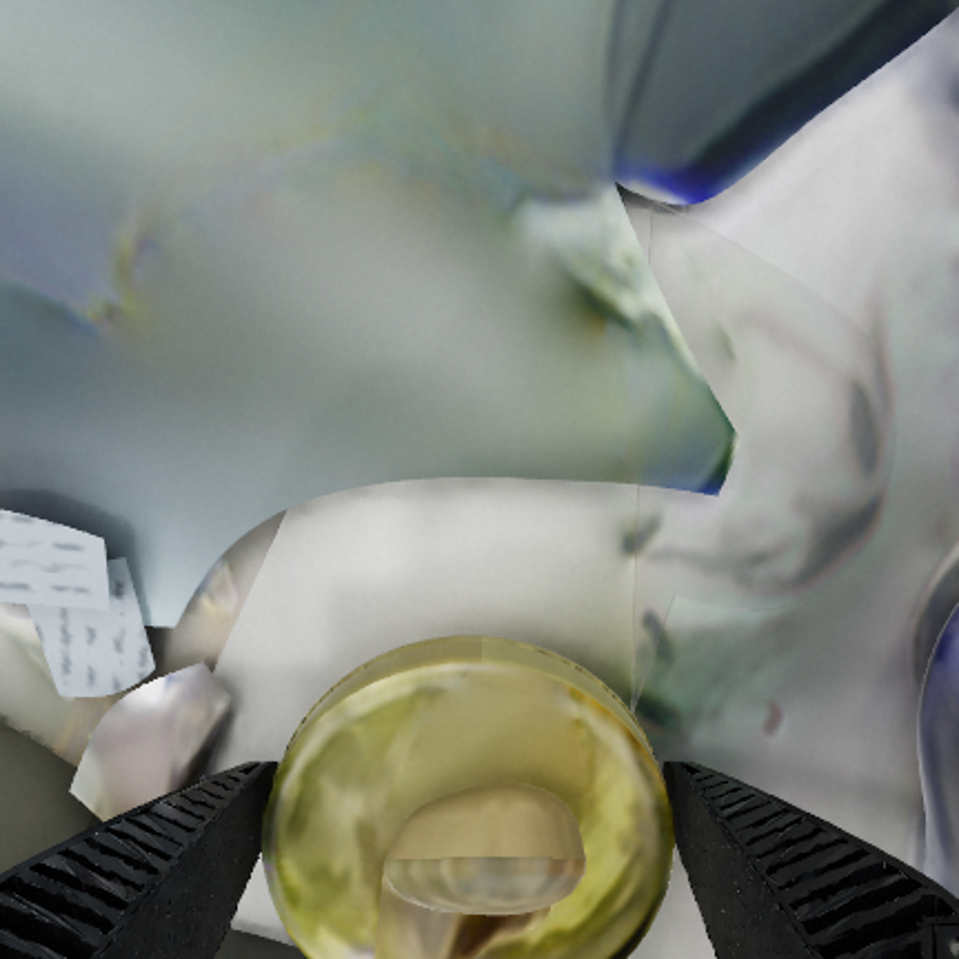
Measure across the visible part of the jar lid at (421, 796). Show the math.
Actual span ≈ 7.9 cm
Endpoints: (266, 796), (669, 796)
Span in pixels = 669 - 266 = 403 px
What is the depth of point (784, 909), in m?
0.08
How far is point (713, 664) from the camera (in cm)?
13.7
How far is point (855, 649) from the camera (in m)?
0.14
